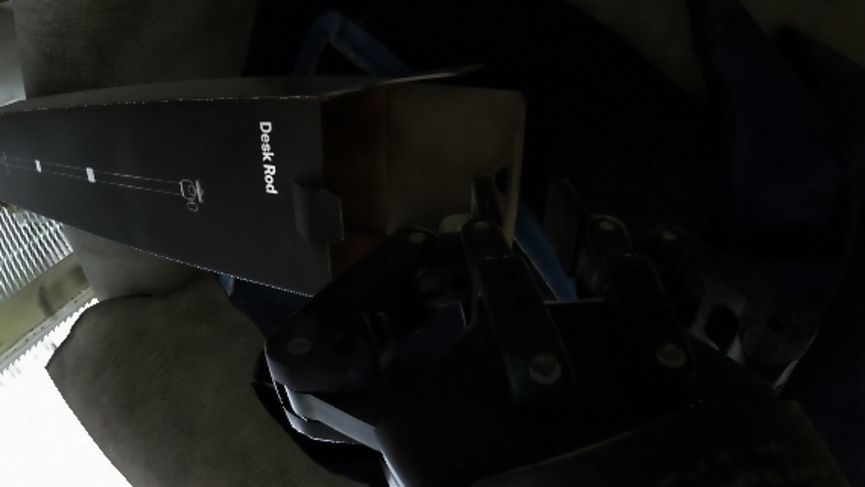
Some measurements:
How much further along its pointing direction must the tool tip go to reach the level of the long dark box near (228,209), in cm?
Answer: I'd say 1.0 centimeters.
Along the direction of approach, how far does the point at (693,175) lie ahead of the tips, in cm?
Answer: 5.1 centimeters ahead.
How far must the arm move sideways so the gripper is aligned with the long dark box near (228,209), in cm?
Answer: For the long dark box near (228,209): 12.3 centimeters to the left.
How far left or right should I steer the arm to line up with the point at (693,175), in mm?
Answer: Something like 114 millimeters to the right.
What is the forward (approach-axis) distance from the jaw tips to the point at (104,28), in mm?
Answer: 154 millimeters ahead.
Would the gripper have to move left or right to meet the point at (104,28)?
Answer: For the point at (104,28), it's left.
